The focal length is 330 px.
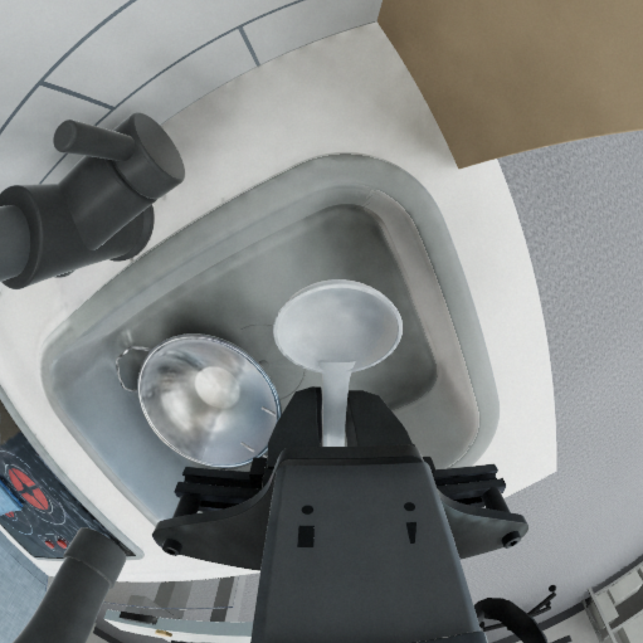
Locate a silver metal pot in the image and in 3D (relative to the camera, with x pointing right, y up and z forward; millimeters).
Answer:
(205, 386), at (-82, -45, 221)

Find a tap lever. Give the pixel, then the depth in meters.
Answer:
(150,160), 0.076 meters

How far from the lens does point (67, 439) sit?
0.559 ft

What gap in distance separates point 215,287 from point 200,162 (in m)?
0.09

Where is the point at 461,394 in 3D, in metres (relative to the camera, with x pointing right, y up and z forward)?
(0.080, -0.040, 0.173)

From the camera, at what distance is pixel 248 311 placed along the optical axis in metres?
0.20

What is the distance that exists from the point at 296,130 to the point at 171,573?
34.4 centimetres

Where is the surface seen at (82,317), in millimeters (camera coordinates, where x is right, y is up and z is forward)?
(-120, 5, 137)

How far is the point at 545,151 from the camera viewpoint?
0.65 meters

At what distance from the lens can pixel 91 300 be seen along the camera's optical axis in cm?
13.5

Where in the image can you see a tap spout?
[73,597]

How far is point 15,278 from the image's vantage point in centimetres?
6.9

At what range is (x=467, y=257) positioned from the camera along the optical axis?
13.2 cm

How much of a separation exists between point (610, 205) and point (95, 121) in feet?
3.75

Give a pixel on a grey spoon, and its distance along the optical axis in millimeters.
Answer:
(365, 334), 116 millimeters

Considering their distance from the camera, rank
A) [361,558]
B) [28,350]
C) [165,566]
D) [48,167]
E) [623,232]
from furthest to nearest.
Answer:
[623,232]
[165,566]
[28,350]
[48,167]
[361,558]

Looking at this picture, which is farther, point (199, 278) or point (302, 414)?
point (199, 278)

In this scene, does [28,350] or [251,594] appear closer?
[28,350]

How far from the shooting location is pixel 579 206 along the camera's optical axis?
691 mm

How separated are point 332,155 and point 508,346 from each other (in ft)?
0.39

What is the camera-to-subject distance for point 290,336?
11.1cm
